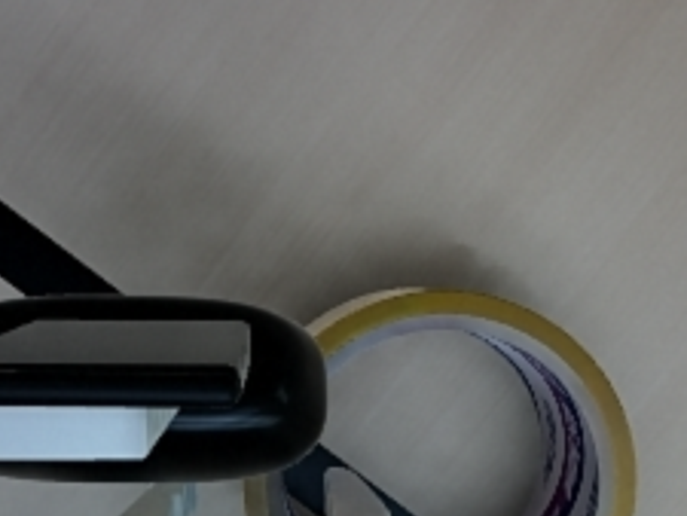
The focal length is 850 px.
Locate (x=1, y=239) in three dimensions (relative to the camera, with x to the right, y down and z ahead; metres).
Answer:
(-0.098, -0.005, 0.236)

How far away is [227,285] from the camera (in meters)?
0.242

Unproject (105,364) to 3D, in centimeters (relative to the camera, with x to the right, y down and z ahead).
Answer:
(-2.4, 1.1, 8.3)

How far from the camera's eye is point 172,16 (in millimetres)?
243

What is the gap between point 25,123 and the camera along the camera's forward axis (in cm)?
23.8

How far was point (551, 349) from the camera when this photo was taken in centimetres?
20.6

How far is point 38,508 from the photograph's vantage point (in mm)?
235

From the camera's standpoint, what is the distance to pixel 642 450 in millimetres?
252

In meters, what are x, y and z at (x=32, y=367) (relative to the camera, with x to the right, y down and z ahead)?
(-0.032, 0.011, 0.082)

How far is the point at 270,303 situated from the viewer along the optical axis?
0.243m

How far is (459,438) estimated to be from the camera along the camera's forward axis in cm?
24.7

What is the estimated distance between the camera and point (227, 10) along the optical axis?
244mm
